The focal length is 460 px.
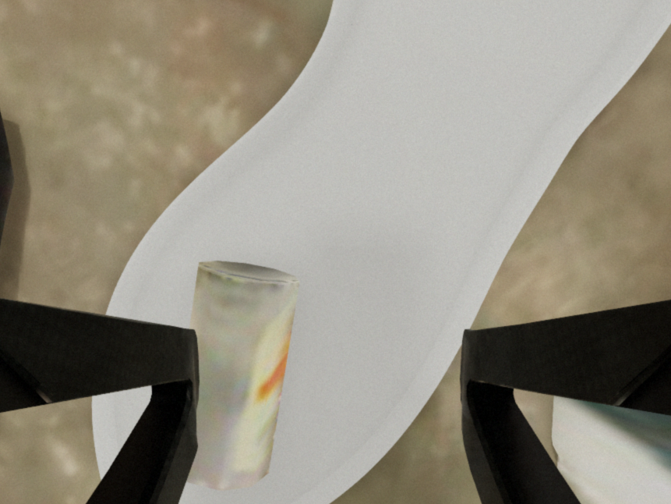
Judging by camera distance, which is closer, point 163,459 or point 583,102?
point 163,459

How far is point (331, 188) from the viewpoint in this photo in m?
0.158

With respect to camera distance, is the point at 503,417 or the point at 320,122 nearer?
the point at 503,417

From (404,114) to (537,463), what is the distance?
113 millimetres

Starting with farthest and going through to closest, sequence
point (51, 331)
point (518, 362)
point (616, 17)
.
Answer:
point (616, 17) > point (518, 362) > point (51, 331)

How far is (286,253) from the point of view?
162 mm

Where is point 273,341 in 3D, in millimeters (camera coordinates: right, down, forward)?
(-19, 26, 136)

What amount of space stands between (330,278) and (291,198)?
31 millimetres

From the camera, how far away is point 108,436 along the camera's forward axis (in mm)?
169

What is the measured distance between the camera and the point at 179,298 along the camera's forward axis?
16.4 cm

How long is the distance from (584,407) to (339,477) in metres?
0.095

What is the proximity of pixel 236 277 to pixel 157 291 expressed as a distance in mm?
48

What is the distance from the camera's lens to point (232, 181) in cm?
15.8

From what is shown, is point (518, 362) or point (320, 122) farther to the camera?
point (320, 122)

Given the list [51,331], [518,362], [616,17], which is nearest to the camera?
[51,331]

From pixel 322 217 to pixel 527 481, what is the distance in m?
0.107

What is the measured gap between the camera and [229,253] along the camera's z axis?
162 mm

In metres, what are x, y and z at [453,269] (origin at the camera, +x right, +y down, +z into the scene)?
(0.041, 0.006, 0.162)

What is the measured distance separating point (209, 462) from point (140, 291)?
0.064 meters

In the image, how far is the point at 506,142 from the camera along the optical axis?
15.4 cm

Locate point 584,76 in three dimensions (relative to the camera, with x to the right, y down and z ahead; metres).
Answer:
(0.079, -0.056, 0.150)

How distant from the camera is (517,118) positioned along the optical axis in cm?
15.3

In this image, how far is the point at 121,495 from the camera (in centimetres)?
6.5
